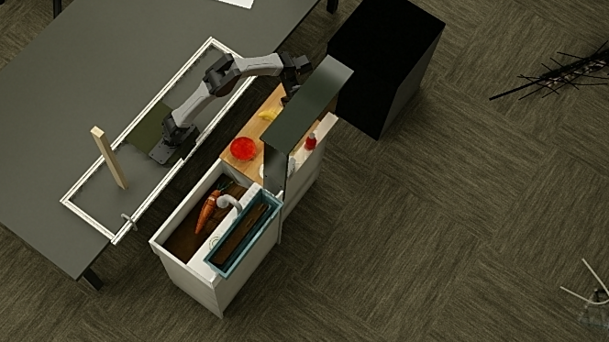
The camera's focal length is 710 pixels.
sensor-to-brown rectangular slab at (236,240) distance (metres): 2.3
depth at the red plate at (242,148) (metres): 2.6
the red plate at (242,148)–the orange carrot at (204,211) distance (metres): 0.3
depth reading for the orange carrot at (204,211) (metres): 2.6
depth of the point at (163,10) (metres): 2.9
estimated 3D distance, the point at (361,228) to the brown rectangular slab at (236,240) (metres): 0.9
